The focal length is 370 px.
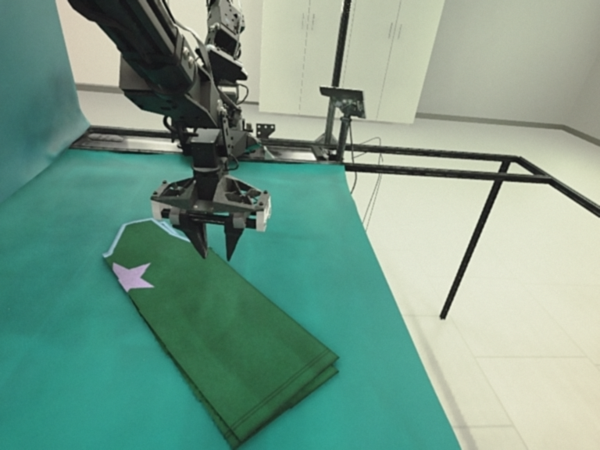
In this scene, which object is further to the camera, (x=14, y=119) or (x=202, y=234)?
(x=14, y=119)

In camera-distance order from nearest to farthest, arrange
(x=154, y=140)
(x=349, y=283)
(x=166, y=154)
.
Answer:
(x=349, y=283), (x=166, y=154), (x=154, y=140)

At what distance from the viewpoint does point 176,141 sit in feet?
3.608

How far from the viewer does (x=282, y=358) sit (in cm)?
46.0

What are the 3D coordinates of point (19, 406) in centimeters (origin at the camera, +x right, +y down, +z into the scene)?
(-29.4, 19.0, 38.5)

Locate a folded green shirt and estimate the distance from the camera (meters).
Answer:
(191, 314), 0.507 meters

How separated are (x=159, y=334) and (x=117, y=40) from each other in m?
0.351

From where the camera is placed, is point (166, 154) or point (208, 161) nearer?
point (208, 161)

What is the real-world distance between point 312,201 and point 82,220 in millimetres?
468

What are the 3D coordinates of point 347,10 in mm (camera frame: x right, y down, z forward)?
(125, -567, 974)

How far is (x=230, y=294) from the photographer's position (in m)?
0.547

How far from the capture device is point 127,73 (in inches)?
12.58

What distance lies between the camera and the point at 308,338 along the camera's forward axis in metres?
0.491

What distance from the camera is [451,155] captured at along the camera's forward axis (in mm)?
1217

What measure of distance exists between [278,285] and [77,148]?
700 mm

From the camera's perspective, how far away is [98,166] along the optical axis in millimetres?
896

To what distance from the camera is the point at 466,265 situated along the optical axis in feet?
4.797

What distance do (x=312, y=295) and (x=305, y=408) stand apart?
18.9 centimetres
